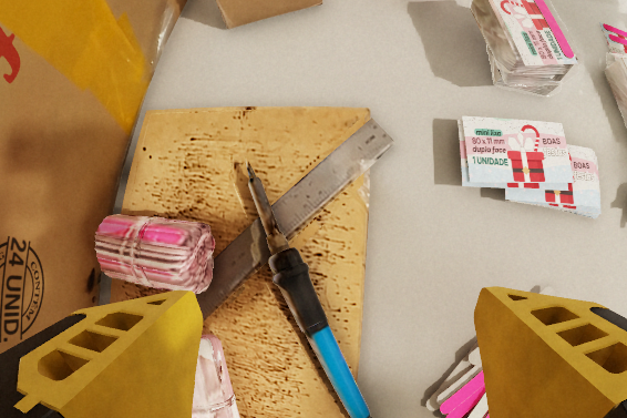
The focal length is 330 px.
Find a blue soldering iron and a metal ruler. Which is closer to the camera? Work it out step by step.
Blue soldering iron: at (307, 316), depth ≈ 18.7 cm
Metal ruler: at (341, 175), depth ≈ 23.0 cm
Compare the depths: 18.7 < 23.0
Closer to the camera: blue soldering iron
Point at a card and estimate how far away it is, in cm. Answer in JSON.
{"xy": [509, 157], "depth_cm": 21.9}
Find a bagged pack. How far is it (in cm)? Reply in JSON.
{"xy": [518, 32], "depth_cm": 20.0}
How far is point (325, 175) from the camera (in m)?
0.230
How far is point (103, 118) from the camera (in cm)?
19.6
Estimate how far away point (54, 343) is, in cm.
4.5
